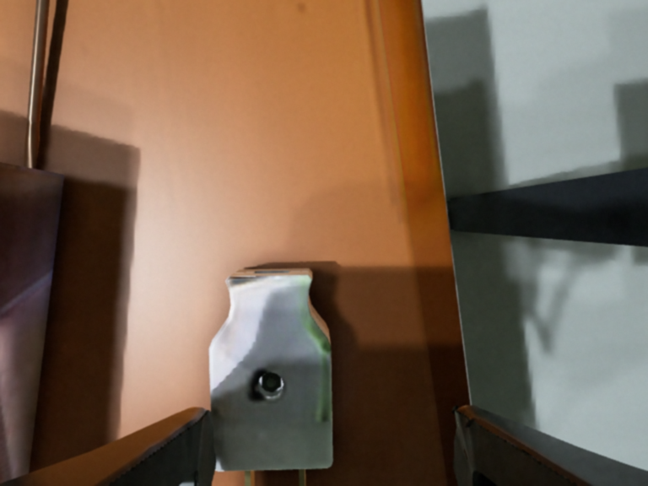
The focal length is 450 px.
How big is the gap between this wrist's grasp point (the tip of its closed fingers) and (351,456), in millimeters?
29

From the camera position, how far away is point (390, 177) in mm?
115

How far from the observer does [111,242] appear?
114 mm

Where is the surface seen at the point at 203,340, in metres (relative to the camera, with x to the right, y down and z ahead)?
(-0.031, 0.025, 0.116)

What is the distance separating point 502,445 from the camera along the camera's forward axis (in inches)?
2.72

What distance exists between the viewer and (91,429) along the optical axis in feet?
0.38

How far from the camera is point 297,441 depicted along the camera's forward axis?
3.96 inches

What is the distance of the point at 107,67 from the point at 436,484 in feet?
0.45

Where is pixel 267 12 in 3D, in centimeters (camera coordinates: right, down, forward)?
(-1.4, -5.7, 11.2)

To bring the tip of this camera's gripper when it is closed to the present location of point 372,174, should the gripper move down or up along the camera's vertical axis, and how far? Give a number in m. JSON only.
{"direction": "up", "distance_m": 0.057}

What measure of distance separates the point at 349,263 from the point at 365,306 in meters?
0.01

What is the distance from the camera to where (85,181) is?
0.11 meters

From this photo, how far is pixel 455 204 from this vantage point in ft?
1.92

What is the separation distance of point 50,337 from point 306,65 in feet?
0.31

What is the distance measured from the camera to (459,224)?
0.58 meters

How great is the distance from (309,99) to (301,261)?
0.04 metres

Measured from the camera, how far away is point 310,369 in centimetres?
10.0

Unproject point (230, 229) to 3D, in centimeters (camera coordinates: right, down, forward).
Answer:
(-2.4, -0.4, 11.5)

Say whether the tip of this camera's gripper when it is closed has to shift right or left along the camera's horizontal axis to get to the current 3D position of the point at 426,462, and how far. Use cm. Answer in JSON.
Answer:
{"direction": "right", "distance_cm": 2.5}

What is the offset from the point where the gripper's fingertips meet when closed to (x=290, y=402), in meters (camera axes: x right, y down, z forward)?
(-0.009, -0.004, 0.006)

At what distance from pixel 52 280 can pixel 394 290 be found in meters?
0.09

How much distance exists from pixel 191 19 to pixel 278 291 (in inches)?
2.79
